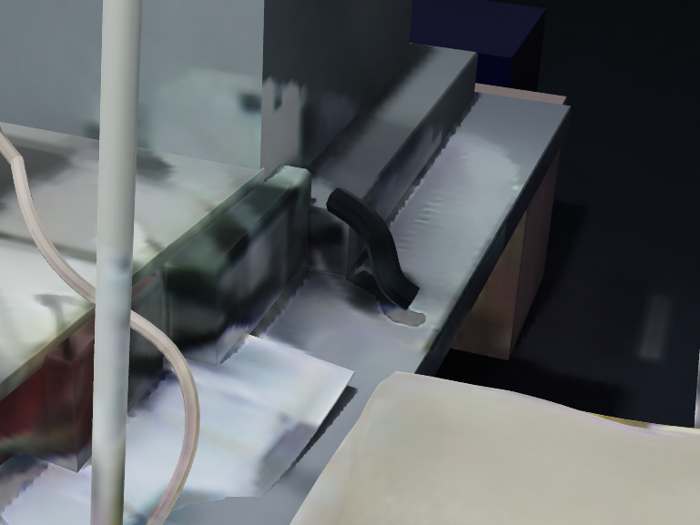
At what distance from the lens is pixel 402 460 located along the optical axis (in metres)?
0.951

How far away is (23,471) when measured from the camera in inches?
37.84

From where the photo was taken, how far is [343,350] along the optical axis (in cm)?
117.4

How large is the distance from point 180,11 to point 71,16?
117mm

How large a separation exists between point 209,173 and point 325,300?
0.170 m

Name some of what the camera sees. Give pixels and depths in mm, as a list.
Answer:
- beige hose (160, 509): 769 mm

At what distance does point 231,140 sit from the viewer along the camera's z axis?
1.219m

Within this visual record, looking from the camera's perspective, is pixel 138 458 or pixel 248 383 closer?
pixel 138 458

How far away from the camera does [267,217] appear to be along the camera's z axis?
1.174 m

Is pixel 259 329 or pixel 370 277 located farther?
pixel 370 277

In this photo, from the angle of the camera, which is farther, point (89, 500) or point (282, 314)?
point (282, 314)

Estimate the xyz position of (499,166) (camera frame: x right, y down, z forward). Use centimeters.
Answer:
(18.3, -11.7, 157.6)

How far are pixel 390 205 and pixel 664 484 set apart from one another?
0.565 metres

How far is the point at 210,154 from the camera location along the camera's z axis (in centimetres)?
123.3

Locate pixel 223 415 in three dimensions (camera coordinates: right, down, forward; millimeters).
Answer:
(-104, 125, 1050)

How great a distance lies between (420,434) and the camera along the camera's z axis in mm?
975

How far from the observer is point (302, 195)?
1.258 m

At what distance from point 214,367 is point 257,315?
98 millimetres
